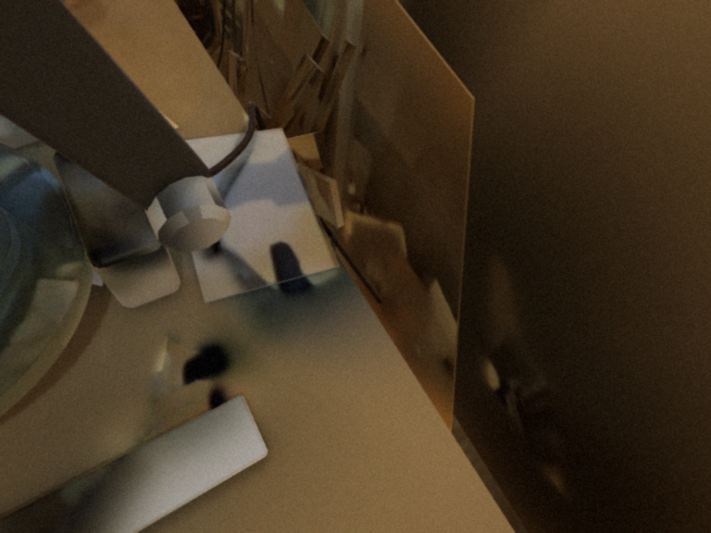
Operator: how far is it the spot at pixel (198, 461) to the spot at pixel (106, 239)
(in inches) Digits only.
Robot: 8.1
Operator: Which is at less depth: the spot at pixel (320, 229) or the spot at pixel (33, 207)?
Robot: spot at pixel (33, 207)
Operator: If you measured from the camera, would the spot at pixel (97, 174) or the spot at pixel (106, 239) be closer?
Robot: spot at pixel (97, 174)
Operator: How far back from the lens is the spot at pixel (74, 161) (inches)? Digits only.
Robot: 9.5
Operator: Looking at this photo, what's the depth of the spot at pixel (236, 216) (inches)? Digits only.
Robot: 19.1
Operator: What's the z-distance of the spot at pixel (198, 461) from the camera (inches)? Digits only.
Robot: 13.6
